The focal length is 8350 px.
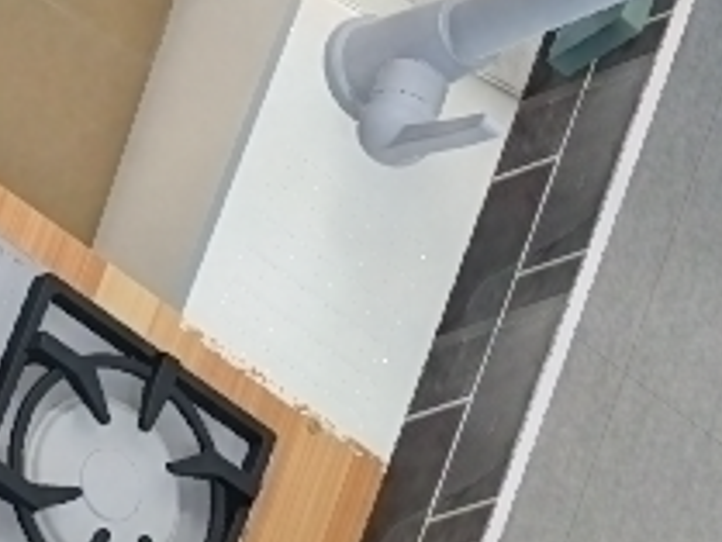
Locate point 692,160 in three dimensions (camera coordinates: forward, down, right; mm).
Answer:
(4491, -59, 178)

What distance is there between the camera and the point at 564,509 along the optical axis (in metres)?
4.375

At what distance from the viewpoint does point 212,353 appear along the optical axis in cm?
356.0

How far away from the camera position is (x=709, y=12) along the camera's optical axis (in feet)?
14.845

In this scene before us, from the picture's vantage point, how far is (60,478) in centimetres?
347.1

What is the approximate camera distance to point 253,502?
351.7 centimetres

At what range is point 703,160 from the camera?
4495 millimetres

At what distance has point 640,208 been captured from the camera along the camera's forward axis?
445.9cm

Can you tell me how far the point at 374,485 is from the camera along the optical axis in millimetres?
3599
